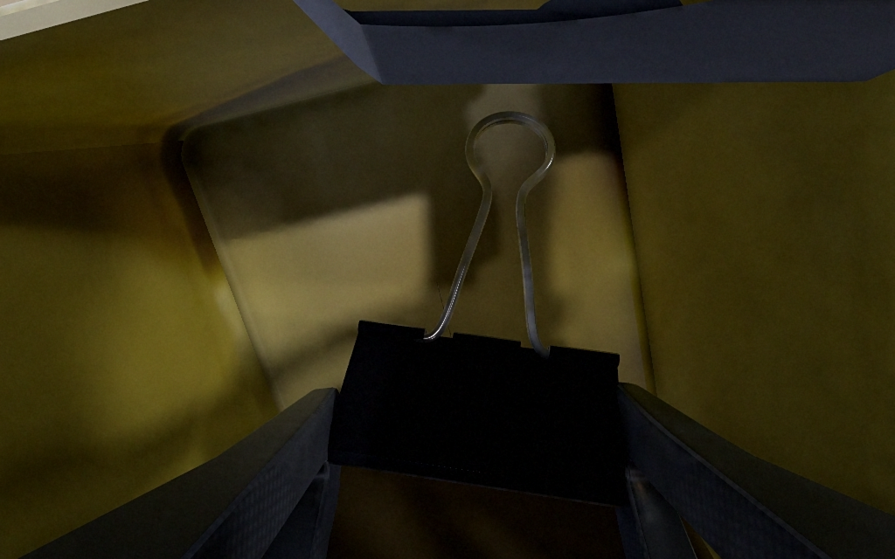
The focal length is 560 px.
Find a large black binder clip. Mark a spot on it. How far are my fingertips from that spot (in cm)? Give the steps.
Where the fingertips would meet: at (474, 409), depth: about 11.0 cm
Large black binder clip: at (427, 383), depth: about 10.4 cm
Ahead = object depth - fingertip depth = 10.4 - 11.0 = -0.6 cm
Right of the fingertips: about -0.9 cm
Down from the fingertips: about -0.6 cm
Distance = sqrt(ahead^2 + right^2 + down^2) = sqrt((-0.6)^2 + (-0.9)^2 + (-0.6)^2) = 1.2 cm
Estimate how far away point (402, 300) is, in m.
0.160
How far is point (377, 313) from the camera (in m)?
0.161
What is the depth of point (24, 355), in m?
0.086
